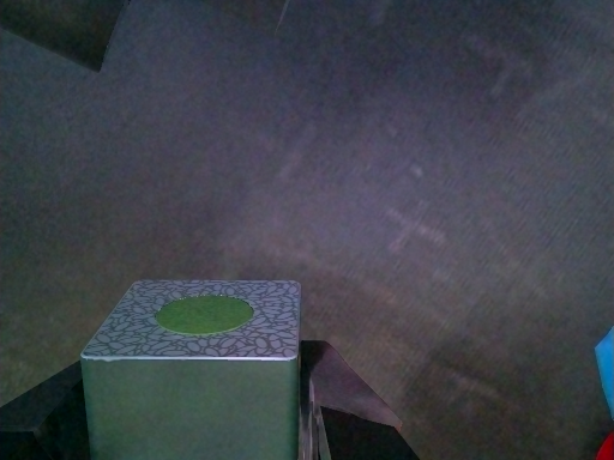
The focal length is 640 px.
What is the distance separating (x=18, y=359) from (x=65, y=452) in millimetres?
97

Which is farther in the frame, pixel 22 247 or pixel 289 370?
pixel 22 247

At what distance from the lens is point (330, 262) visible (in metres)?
0.188

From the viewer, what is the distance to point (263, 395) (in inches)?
4.24

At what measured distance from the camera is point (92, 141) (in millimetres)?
177

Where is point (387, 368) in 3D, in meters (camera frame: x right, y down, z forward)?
(0.025, 0.043, 0.199)

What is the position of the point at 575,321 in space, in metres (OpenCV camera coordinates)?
(0.082, 0.028, 0.195)

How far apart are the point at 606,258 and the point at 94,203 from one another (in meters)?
0.151

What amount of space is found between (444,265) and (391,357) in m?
0.034

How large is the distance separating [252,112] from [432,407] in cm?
10.9

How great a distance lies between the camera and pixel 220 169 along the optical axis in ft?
0.589

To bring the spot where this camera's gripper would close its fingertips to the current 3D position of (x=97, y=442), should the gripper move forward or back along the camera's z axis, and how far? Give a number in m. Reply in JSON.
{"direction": "back", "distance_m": 0.026}

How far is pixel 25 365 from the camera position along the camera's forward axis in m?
0.197

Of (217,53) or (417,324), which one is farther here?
(417,324)

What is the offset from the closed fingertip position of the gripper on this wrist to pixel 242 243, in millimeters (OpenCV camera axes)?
(1, -24, 50)

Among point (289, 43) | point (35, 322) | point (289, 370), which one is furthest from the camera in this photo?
point (35, 322)

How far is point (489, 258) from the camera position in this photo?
18.9cm

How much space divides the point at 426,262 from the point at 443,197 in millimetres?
20

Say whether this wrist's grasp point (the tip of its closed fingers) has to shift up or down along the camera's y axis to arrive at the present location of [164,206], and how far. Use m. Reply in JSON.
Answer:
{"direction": "up", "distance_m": 0.035}

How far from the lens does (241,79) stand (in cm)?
17.2

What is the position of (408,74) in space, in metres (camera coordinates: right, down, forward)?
(0.027, -0.042, 0.173)

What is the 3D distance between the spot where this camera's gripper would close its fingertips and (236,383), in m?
0.030

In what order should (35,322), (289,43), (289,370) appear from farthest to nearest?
(35,322) → (289,43) → (289,370)

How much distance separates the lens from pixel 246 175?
0.180 meters

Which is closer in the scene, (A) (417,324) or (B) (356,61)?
(B) (356,61)

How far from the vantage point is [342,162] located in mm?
179
